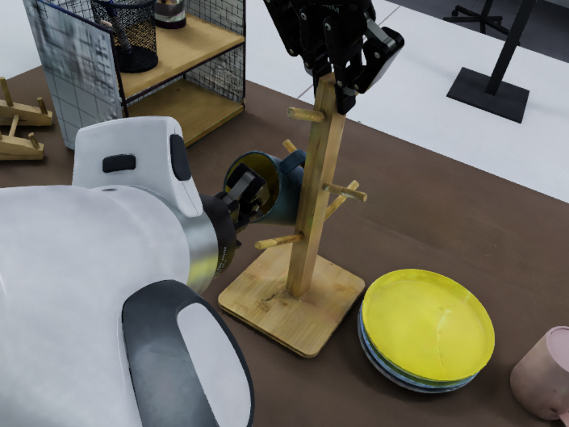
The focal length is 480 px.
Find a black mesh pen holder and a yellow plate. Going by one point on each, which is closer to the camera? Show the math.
Black mesh pen holder: pixel (147, 58), depth: about 76.6 cm
Yellow plate: pixel (426, 316), depth: about 67.8 cm
Compare the depths: 67.8 < 76.6
Closer: yellow plate
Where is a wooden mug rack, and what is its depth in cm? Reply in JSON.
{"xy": [297, 313], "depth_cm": 66.0}
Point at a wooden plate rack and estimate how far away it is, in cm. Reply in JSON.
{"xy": [6, 146], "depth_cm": 75.5}
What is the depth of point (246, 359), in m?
0.610
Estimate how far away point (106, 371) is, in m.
0.194
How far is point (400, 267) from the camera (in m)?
0.775
